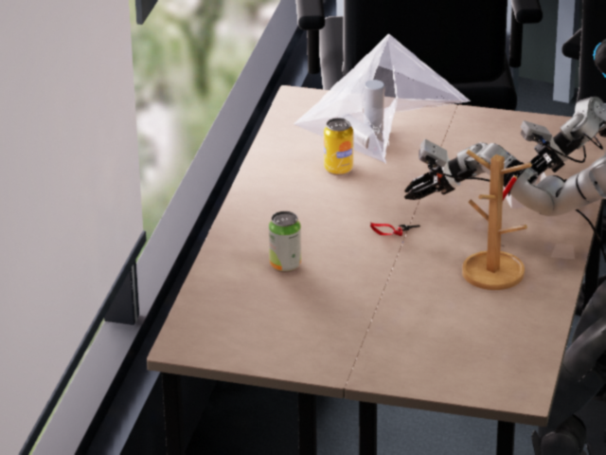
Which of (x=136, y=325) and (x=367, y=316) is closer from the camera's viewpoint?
(x=367, y=316)

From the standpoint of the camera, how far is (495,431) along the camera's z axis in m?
5.21

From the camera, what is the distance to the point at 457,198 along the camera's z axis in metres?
4.62

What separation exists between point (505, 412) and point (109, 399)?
1.09 meters

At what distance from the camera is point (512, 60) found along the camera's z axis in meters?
5.75

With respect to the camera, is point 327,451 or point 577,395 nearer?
point 577,395

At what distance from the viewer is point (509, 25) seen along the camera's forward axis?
586.7cm

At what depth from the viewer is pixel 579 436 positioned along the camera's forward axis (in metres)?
4.58

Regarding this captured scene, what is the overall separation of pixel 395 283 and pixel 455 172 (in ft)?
0.89

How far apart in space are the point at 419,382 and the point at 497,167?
18.43 inches

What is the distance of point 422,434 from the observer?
5.21 metres

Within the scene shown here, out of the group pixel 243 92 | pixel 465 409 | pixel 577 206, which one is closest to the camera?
pixel 465 409

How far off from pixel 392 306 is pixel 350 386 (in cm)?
27.6

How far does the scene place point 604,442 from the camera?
15.980ft

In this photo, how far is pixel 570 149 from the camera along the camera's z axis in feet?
14.70

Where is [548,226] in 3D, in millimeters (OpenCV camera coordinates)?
(516, -3, 4526)

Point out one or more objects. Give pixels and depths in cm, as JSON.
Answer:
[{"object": "wooden tree stand", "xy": [490, 267], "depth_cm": 436.1}, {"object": "yellow drink can", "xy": [339, 154], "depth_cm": 467.1}, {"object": "clear plastic bag", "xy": [407, 87], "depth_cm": 490.2}, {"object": "grey cylinder", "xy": [373, 100], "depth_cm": 480.2}]

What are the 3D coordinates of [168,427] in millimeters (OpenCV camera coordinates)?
(-266, 393, 4240)
